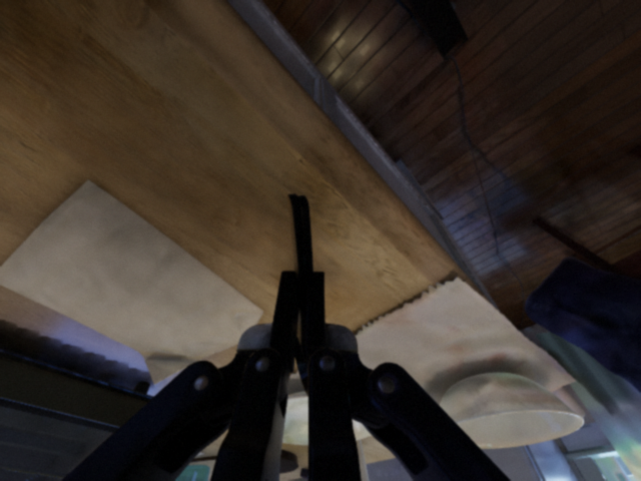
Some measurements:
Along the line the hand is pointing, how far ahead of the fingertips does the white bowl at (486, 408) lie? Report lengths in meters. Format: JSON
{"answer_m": 0.007}
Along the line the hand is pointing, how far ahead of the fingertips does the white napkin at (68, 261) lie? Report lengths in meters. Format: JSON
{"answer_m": 0.049}
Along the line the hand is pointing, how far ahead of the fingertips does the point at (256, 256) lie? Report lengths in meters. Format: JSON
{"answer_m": 0.051}
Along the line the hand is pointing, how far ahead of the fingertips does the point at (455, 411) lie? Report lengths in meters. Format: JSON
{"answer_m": 0.012}
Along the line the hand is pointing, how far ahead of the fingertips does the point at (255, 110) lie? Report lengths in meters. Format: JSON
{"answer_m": 0.051}
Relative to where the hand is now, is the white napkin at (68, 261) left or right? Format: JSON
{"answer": "left"}
